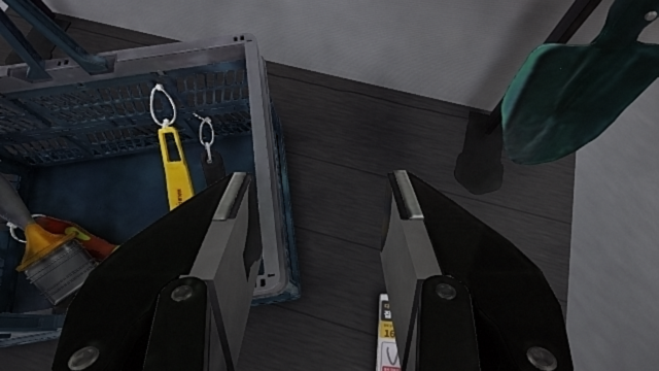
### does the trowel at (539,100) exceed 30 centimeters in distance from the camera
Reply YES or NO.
NO.

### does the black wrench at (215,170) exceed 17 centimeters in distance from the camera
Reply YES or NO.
YES.

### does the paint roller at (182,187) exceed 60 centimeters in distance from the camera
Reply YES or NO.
NO.

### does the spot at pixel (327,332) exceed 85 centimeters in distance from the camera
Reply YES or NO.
NO.

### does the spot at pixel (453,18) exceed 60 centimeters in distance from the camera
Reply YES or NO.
NO.

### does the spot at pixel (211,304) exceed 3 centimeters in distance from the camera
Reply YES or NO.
YES.

